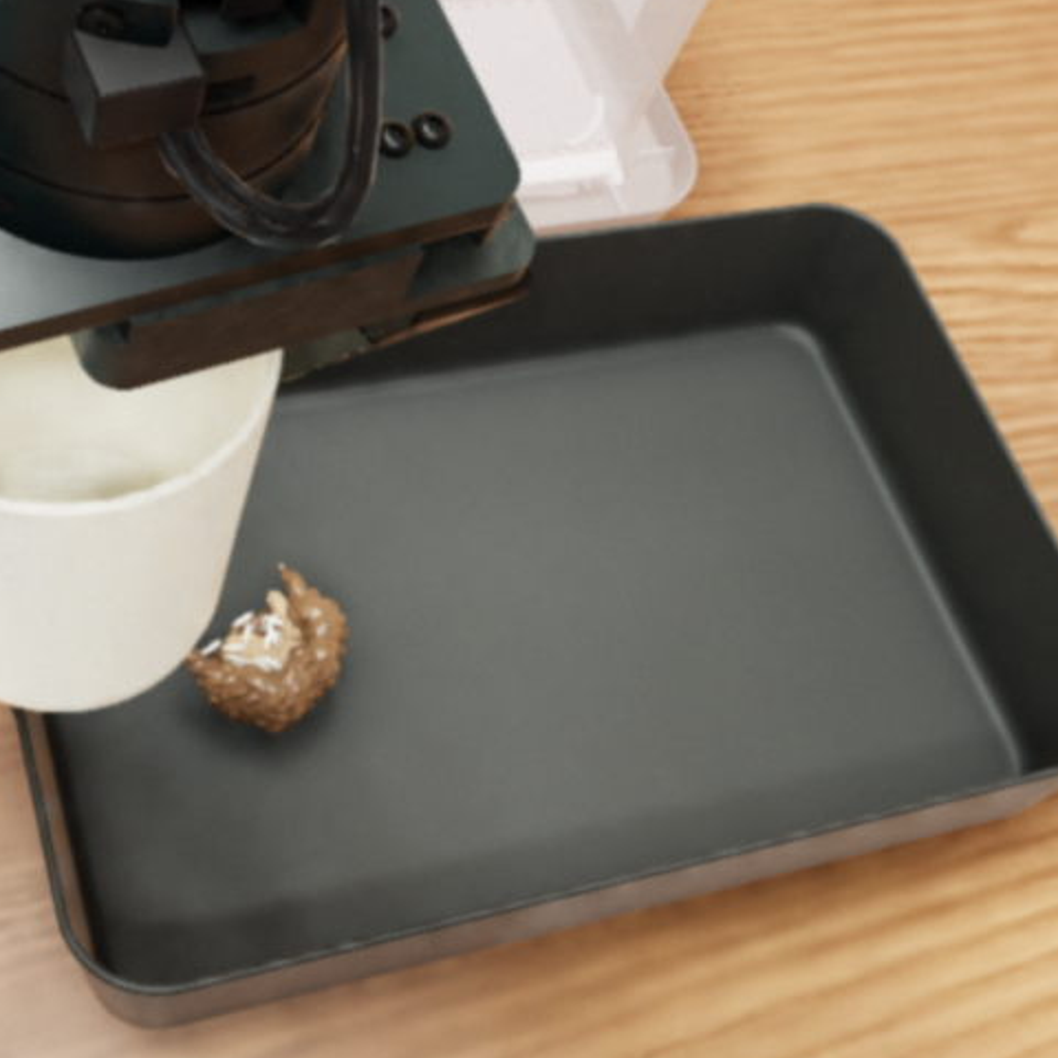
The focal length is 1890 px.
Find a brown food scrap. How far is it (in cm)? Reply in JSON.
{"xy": [243, 675], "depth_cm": 44.3}
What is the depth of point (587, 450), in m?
0.528
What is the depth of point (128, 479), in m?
0.400
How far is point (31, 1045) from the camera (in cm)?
41.2
